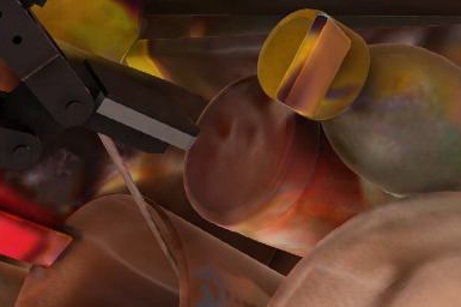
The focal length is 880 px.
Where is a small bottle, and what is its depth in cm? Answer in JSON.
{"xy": [363, 110], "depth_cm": 28.6}
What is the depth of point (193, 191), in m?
0.361
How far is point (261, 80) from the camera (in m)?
0.287
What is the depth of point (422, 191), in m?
0.304
